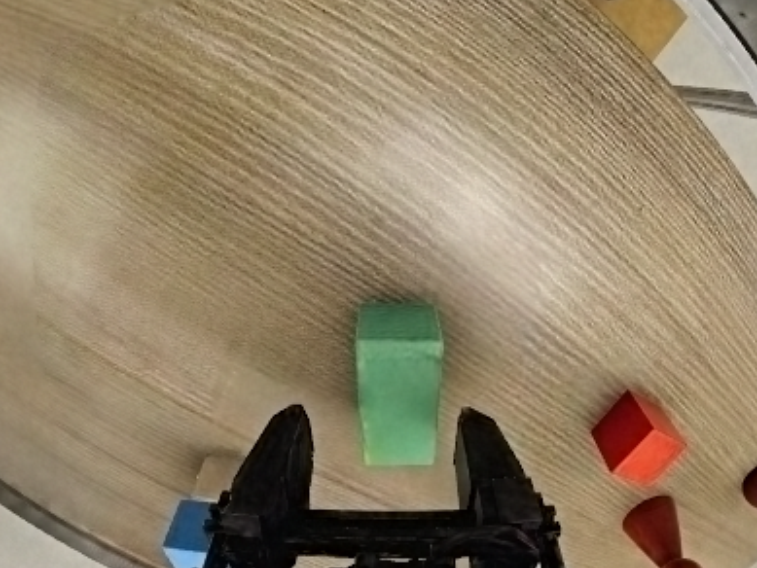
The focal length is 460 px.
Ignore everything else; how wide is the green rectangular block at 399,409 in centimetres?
It measures about 2.8 cm.

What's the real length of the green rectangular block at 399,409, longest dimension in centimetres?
It's 6.3 cm long.

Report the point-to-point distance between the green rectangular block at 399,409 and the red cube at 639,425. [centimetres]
Straight line: 10.9 cm.

